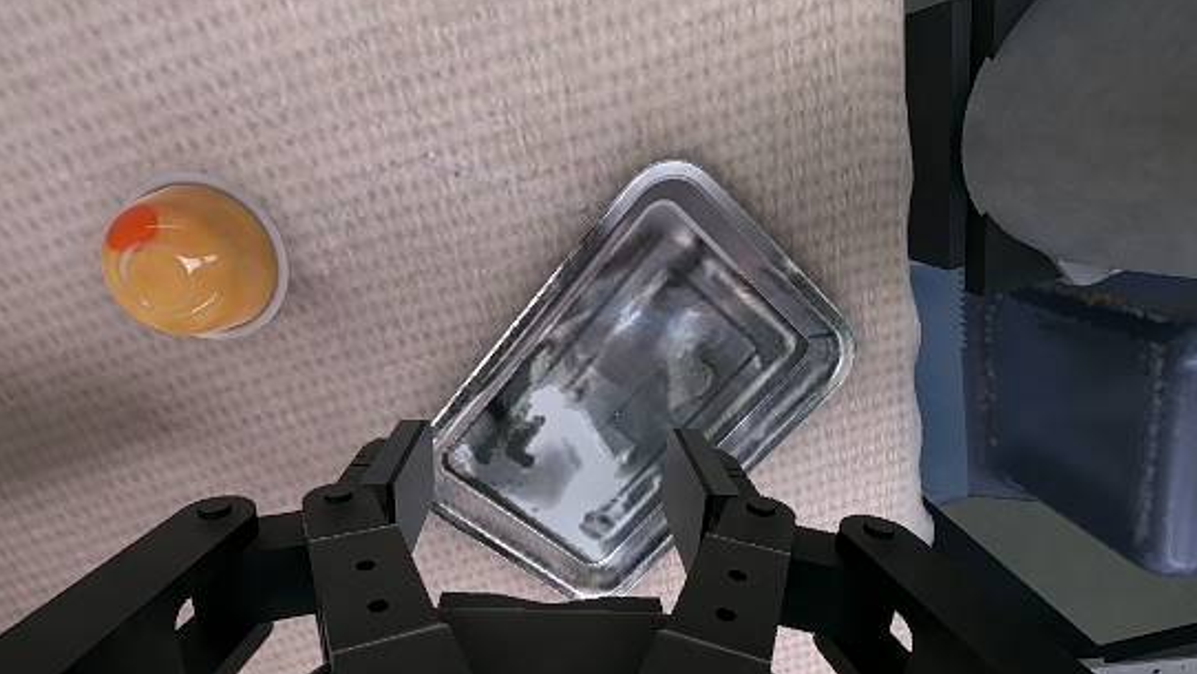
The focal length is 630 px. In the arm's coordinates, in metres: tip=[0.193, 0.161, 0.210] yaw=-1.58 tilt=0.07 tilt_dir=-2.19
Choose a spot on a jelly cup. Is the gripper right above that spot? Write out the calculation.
Jelly cup: pixel (224, 272)
Where the gripper would land: (528, 281)
Error right in the image ≈ -0.148 m
Error up in the image ≈ 0.008 m
Image right, in the arm's axes = (cos(yaw), sin(yaw)) = (cos(-1.58), sin(-1.58)) = (-0.009, -1.000)
Image up, in the arm's axes = (-sin(yaw), cos(yaw)) = (1.000, -0.009)
Move = error right × image right + error up × image up = -0.148 × (-0.009, -1.000) + 0.008 × (1.000, -0.009) = (0.009, 0.148) m
Target = tip + move = (0.193, 0.161) + (0.009, 0.148) = (0.202, 0.309) m
Length of the move = √(0.009² + 0.148²) = 0.148 m
Lined up (within 0.02 m)? 0.148 ≥ 0.02, so no
